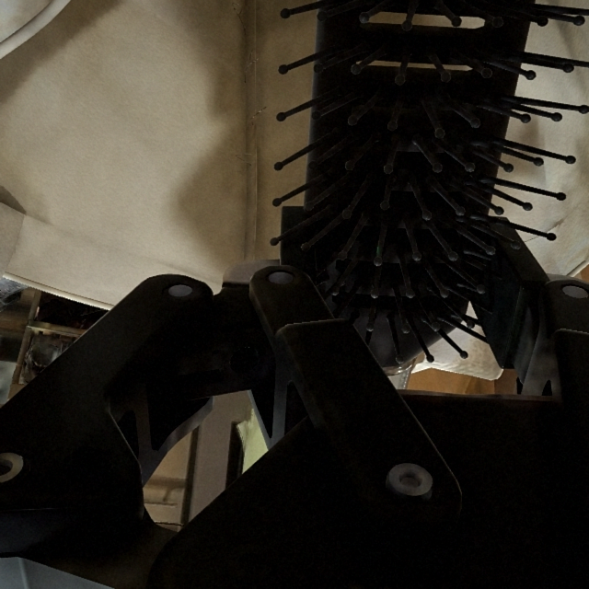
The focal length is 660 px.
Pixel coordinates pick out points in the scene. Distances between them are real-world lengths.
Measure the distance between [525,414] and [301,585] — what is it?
0.148ft

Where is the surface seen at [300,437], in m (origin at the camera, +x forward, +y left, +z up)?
(0.091, -0.001, -0.020)

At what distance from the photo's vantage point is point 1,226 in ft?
0.862

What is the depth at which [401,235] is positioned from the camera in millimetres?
159

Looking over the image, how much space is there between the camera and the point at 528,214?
0.290 m

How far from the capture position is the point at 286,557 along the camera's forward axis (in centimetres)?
7.4

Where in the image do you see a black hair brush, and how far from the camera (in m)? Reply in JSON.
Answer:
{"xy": [391, 181], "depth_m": 0.143}

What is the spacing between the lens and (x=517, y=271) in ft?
0.455

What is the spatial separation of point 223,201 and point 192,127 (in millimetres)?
42

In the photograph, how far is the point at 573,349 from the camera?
102mm

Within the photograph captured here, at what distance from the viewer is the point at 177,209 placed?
0.330m

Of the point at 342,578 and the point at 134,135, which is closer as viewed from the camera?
the point at 342,578

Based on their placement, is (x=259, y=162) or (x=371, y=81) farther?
(x=259, y=162)

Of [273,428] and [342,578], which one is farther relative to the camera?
[273,428]

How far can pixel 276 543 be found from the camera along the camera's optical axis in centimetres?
7.6

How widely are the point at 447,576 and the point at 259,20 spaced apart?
37.9 cm

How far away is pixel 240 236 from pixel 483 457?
10.63 inches

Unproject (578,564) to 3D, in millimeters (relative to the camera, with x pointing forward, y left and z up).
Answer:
(75, -32, -31)
